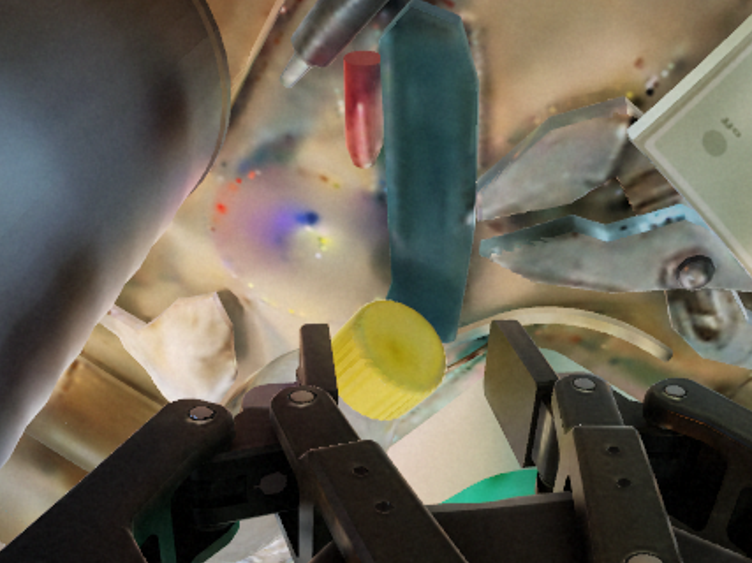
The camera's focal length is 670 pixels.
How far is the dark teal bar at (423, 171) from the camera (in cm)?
16.9
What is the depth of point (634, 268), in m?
0.159
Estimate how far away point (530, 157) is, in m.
0.159
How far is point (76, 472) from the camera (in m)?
0.228
